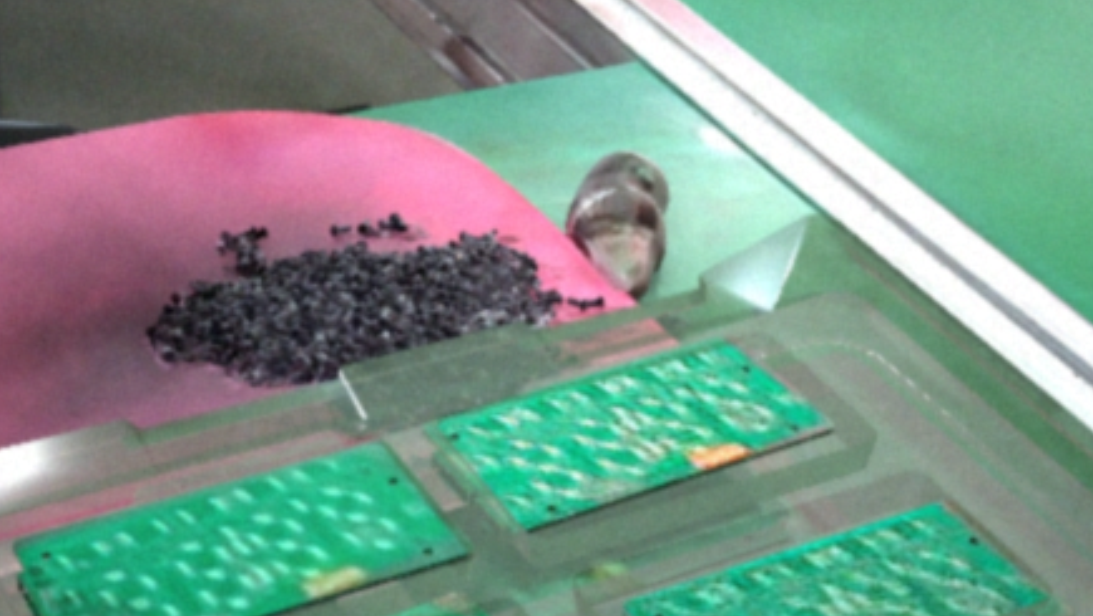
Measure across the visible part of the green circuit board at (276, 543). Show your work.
Physical size ~ 9.5 cm
Opposite edges: (30, 611), (429, 502)
Size in pixels = sqrt((429 - 30)**2 + (611 - 502)**2) = 414 px
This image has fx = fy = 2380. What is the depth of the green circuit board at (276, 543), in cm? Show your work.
Depth = focal length * physical size / size in pixels = 2380 * 9.5 / 414 = 54.6 cm
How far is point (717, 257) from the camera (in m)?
0.802
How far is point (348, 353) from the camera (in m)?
0.701
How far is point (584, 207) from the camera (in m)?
0.784
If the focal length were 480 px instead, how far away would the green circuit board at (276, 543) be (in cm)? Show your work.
Depth = focal length * physical size / size in pixels = 480 * 9.5 / 414 = 11.0 cm
